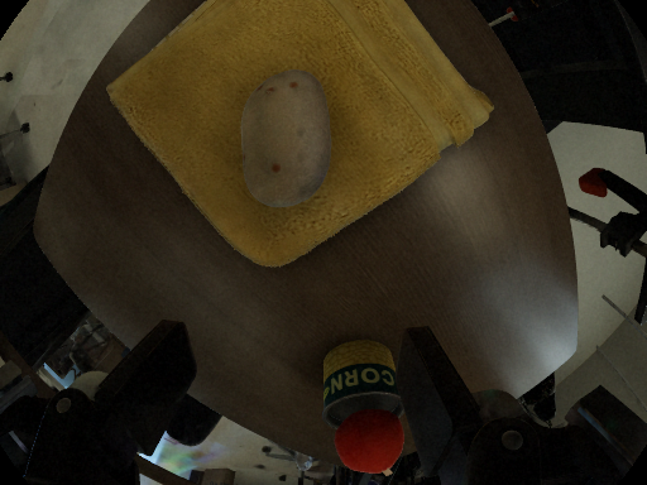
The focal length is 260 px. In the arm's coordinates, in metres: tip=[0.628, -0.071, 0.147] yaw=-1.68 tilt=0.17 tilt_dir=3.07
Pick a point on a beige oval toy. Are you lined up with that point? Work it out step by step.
Beige oval toy: at (273, 115)
Going straight down, the gripper lands at: (305, 242)
Error right in the picture ≈ -0.008 m
Error up in the picture ≈ 0.067 m
Picture right, in the arm's axes = (cos(yaw), sin(yaw)) = (cos(-1.68), sin(-1.68)) = (-0.109, -0.994)
Picture up, in the arm's axes = (-sin(yaw), cos(yaw)) = (0.994, -0.109)
Move = error right * picture right + error up * picture up = -0.008 * (-0.109, -0.994) + 0.067 * (0.994, -0.109) = (0.067, 0.001) m
Goal = tip + move = (0.628, -0.071) + (0.067, 0.001) = (0.695, -0.070) m
Distance to move = sqrt(0.067^2 + 0.001^2) = 0.067 m
Lined up (within 0.02 m)? 0.067 >= 0.02, so no
